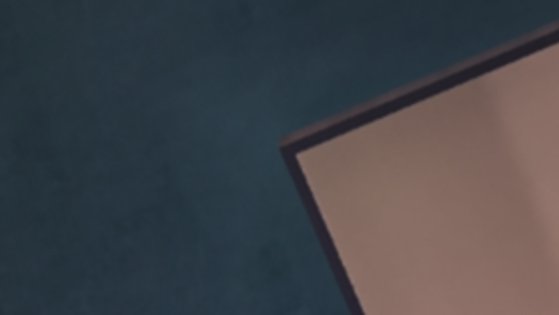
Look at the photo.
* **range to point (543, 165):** 15.0 cm
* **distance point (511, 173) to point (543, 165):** 0.5 cm
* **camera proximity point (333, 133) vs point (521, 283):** point (333, 133)
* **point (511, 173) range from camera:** 15.0 cm
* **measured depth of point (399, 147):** 15.0 cm
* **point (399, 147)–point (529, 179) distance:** 2.2 cm
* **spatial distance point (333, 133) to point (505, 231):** 4.6 cm
